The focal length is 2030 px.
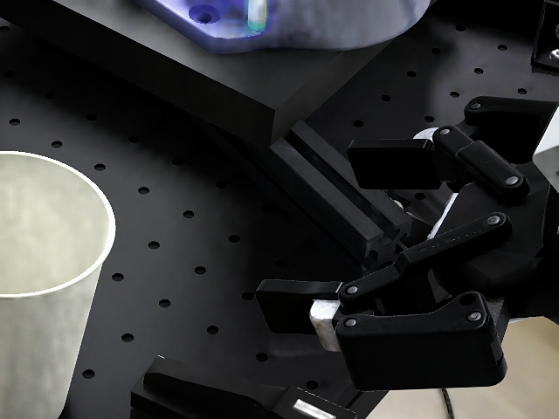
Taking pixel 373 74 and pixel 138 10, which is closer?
pixel 138 10

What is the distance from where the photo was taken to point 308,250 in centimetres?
100.5

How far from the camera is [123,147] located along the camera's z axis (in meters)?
1.052

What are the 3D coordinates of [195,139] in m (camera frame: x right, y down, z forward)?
(-0.044, -0.037, 1.064)

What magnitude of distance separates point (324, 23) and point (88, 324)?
207 millimetres

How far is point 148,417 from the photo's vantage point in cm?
90.6

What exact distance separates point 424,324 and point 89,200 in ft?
0.657

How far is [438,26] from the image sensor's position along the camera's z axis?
1.169m

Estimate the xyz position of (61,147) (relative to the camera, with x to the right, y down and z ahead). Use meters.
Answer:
(-0.113, -0.032, 1.047)

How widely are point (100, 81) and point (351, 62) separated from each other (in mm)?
138

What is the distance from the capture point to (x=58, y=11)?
105.2 cm

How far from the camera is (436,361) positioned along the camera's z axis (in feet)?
2.386

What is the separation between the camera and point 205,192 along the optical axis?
3.384ft

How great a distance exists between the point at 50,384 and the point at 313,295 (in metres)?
0.156

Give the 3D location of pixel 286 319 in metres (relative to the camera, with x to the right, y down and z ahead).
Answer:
(0.003, 0.043, 0.780)

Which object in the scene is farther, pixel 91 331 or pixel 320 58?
pixel 320 58

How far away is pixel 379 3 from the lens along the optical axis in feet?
3.429

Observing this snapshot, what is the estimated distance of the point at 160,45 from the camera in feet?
3.383

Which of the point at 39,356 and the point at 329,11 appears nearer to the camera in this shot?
the point at 39,356

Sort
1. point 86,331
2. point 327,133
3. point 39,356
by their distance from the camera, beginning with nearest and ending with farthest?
point 39,356, point 86,331, point 327,133

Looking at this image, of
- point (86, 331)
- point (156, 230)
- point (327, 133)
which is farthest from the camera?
point (327, 133)

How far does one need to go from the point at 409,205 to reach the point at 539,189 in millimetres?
267
